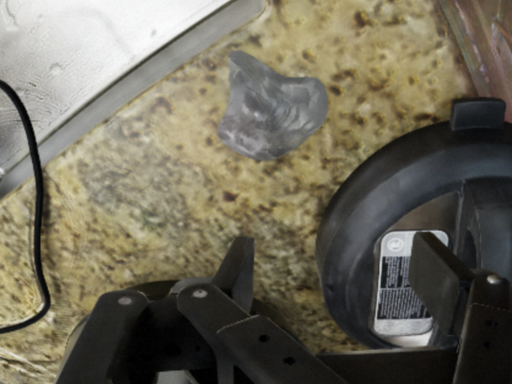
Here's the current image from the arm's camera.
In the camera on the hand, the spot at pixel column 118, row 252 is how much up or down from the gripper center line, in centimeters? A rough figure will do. 9cm down
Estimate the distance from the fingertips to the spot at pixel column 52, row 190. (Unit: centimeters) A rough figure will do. 25cm
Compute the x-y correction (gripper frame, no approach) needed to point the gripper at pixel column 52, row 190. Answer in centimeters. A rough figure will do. 18cm left, 3cm down
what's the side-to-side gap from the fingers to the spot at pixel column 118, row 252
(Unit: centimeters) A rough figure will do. 14cm left
